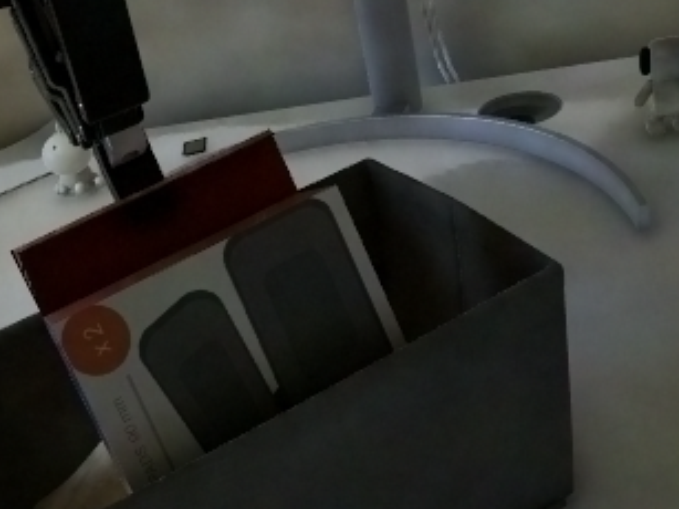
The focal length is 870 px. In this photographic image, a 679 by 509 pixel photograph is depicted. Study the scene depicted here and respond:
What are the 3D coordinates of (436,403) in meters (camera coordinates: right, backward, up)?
(0.037, -0.352, -0.059)

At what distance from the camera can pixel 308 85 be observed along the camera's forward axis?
89.8cm

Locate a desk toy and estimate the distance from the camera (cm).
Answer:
(673, 60), 66.6 cm

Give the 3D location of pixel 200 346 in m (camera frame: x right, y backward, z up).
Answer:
(-0.054, -0.329, -0.035)

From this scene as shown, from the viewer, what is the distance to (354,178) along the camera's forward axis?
0.464 meters

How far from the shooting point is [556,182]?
67.2cm

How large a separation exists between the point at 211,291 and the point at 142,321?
0.096 ft

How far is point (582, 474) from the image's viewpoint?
1.444ft

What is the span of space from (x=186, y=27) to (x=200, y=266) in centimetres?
60.5

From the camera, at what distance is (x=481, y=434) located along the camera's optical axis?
37.4cm

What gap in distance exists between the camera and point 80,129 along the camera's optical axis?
0.345 m

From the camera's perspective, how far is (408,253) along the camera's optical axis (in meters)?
0.469

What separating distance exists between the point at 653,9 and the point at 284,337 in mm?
621

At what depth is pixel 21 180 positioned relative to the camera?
862 millimetres
